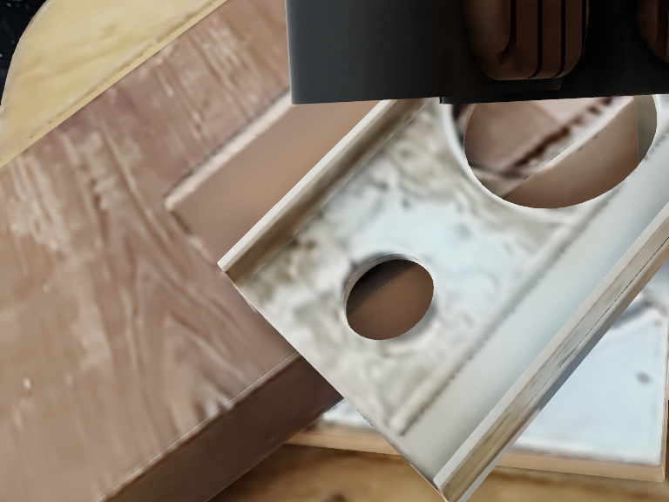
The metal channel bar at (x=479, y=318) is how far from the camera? 14.6cm
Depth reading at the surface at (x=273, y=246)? 15.3cm
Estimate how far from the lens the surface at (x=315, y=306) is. 15.0cm
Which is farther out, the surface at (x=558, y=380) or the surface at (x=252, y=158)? The surface at (x=252, y=158)
